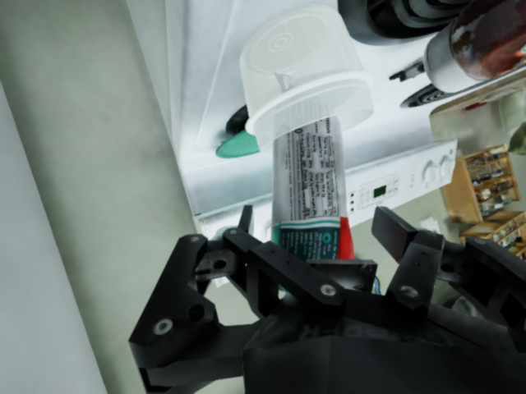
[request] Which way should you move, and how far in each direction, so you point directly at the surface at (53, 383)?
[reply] 0.286 m to the left, 0.232 m down
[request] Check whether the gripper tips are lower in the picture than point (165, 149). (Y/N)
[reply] Y
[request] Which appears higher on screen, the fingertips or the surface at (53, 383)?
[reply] the fingertips
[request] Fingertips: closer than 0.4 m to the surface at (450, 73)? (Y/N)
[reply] Y
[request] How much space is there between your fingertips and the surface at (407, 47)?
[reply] 0.211 m
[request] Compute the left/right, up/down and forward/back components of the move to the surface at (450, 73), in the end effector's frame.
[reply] 0.111 m to the right, 0.100 m up, 0.046 m forward
